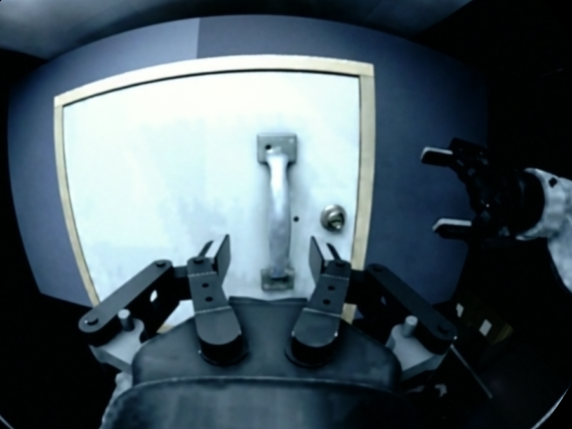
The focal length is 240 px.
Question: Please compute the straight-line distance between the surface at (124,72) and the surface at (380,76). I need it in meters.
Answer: Looks like 0.455 m.

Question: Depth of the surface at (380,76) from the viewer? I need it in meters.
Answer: The depth is 0.350 m.

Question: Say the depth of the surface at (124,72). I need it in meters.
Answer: Looks like 0.297 m.

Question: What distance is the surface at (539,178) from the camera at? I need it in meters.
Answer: About 0.171 m from the camera.

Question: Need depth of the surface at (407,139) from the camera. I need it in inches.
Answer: The depth is 15.3 in.

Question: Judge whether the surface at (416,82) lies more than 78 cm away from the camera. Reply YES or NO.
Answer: NO

